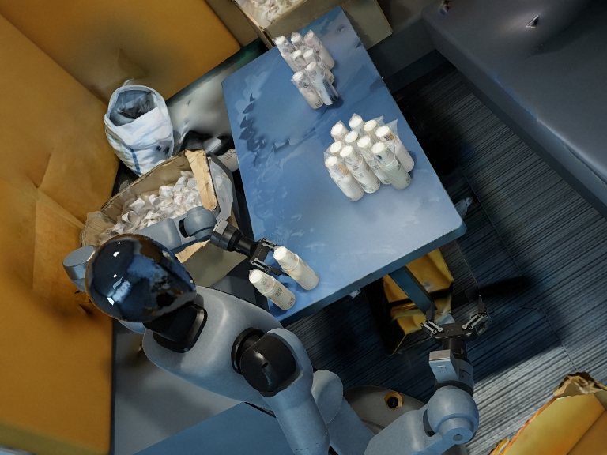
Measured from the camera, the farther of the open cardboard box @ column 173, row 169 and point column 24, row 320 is the open cardboard box @ column 173, row 169.
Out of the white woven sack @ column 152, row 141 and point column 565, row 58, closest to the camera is point column 565, row 58.
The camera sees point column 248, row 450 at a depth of two hundred thirty-one centimetres.
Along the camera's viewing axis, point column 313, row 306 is one hundred sixty-nine centimetres out.
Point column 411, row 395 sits two hundred thirty-three centimetres from the camera.
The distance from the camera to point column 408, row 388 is two hundred thirty-five centimetres.
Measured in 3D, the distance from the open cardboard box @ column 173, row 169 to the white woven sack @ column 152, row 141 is twenty-three centimetres.
